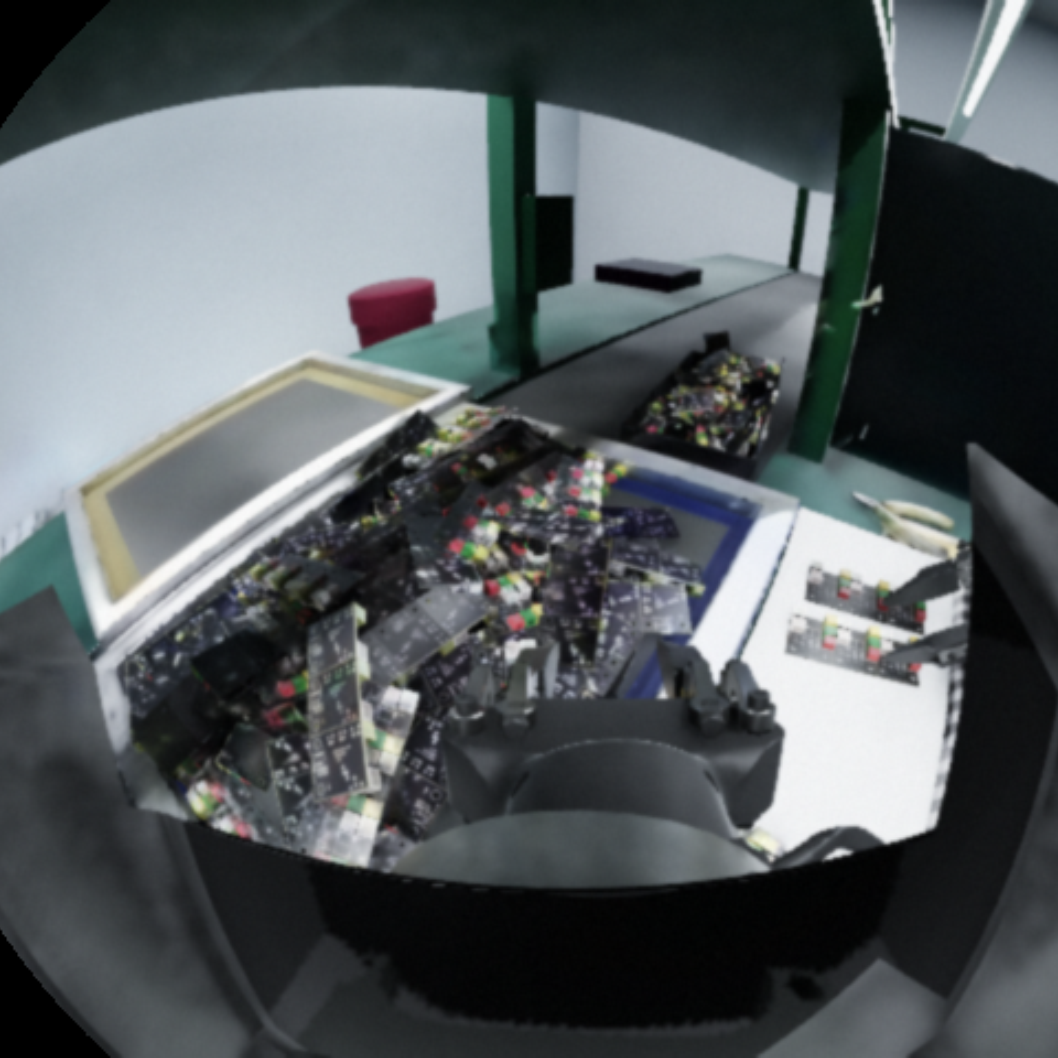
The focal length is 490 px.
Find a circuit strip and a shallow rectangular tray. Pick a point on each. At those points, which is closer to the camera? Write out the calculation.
Circuit strip: at (578, 644), depth: about 29.3 cm
Shallow rectangular tray: at (142, 521), depth: about 40.6 cm
Compare the depths: 29.3 < 40.6
Closer: circuit strip
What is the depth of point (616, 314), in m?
0.99
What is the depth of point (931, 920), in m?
0.01
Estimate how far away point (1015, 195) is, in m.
0.28
